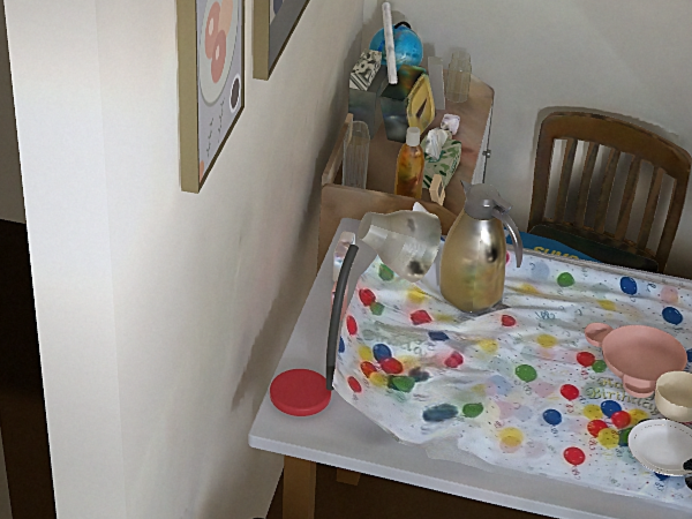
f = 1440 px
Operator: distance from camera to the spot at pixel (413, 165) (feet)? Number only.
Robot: 10.9
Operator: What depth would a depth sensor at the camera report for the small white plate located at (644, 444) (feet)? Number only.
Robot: 9.3
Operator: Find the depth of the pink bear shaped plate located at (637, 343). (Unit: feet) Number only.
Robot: 10.1
